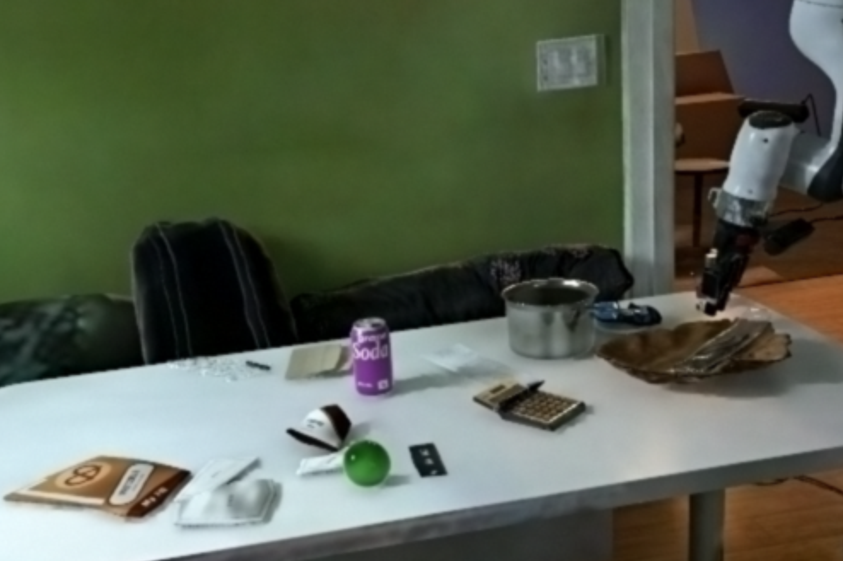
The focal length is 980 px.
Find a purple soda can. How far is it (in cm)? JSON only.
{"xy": [372, 357], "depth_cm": 161.8}
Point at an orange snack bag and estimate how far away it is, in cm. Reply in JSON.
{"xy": [122, 495], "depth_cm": 134.3}
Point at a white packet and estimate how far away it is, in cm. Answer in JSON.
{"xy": [198, 510], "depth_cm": 129.1}
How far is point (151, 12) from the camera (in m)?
2.28
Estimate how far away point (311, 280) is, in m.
2.52
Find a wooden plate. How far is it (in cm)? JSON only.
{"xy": [661, 357], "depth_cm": 165.4}
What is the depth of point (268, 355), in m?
1.91
